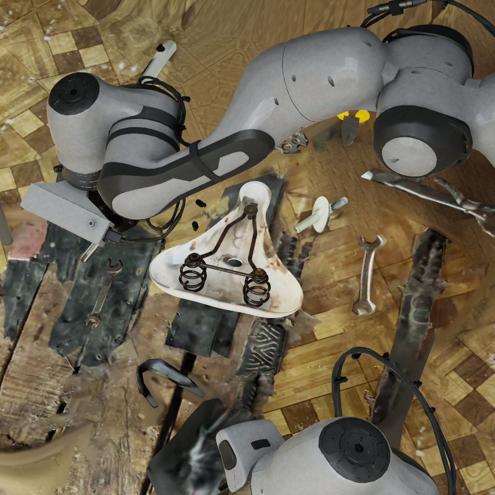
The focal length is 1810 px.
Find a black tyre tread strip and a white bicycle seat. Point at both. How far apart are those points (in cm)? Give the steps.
Black tyre tread strip: pixel (258, 366), depth ≈ 262.6 cm
White bicycle seat: pixel (265, 287), depth ≈ 271.1 cm
Gap in the image plane ≈ 11.4 cm
Depth gap = 271.1 - 262.6 = 8.5 cm
Distance = √(gap in the image plane² + depth gap²) = √(11.4² + 8.5²) = 14.2 cm
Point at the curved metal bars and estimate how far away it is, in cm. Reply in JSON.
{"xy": [482, 219], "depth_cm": 281.7}
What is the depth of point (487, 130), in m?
2.208
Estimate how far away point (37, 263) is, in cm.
272.5
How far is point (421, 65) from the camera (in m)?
2.223
